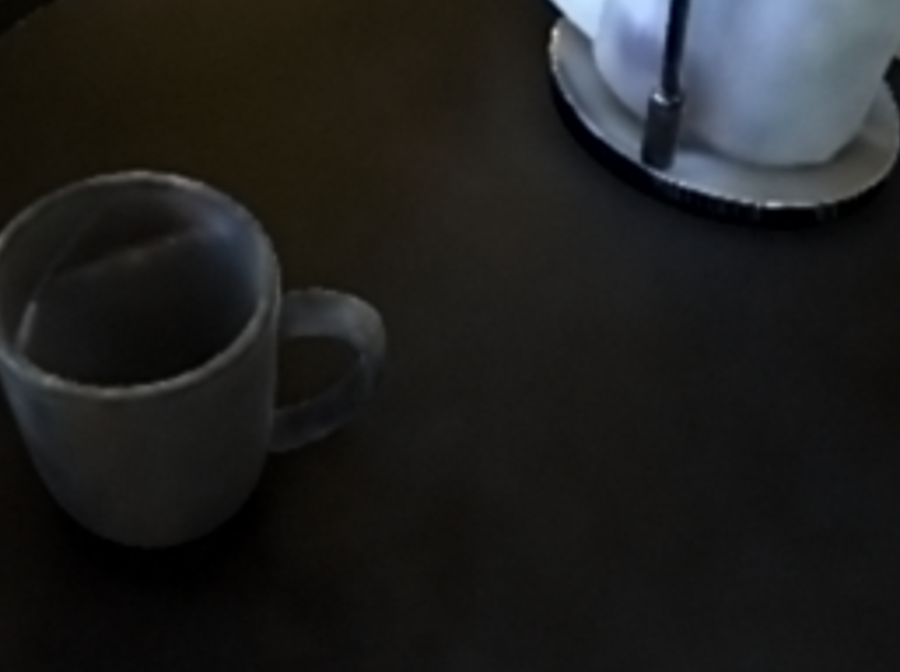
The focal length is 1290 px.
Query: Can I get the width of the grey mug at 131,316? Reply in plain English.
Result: Close to 9.5cm.
